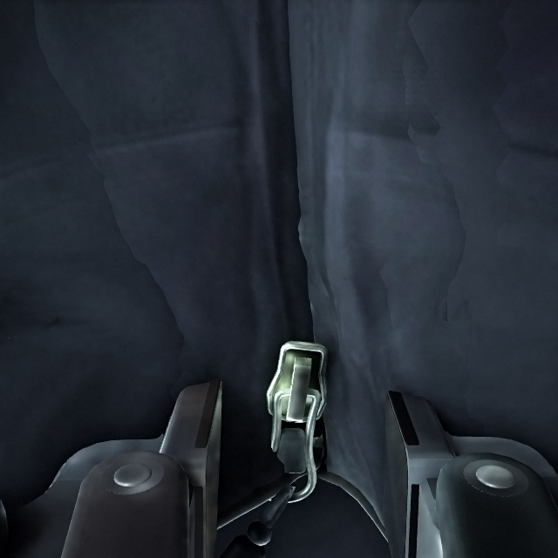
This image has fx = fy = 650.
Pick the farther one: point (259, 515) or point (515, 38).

point (259, 515)

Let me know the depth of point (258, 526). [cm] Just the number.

10.7

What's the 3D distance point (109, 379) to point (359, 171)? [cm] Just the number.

4.7

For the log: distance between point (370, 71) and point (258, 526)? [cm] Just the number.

7.3

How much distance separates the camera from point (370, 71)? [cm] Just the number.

9.1

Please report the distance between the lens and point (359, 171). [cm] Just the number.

9.4

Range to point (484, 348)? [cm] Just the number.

9.2

